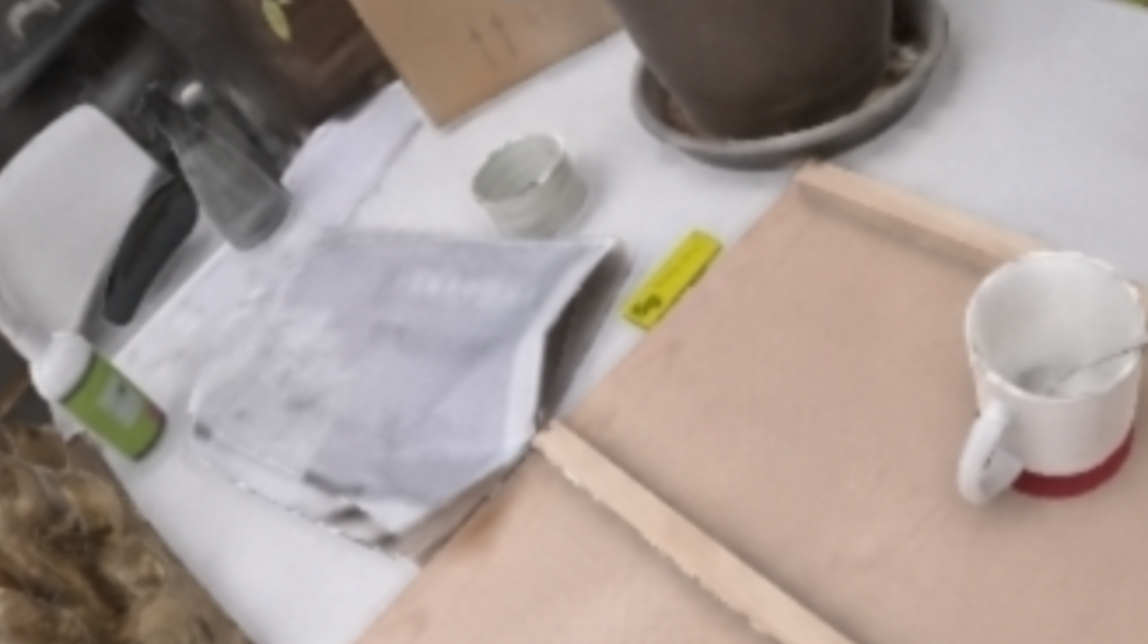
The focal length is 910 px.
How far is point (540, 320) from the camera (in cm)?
61.2
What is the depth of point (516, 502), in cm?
56.6
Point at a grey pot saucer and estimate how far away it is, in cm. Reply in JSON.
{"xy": [908, 47], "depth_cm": 68.8}
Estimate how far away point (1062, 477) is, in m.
0.453
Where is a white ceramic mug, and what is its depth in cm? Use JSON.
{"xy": [1076, 425], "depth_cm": 39.6}
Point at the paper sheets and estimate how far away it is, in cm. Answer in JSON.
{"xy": [456, 386], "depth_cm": 62.1}
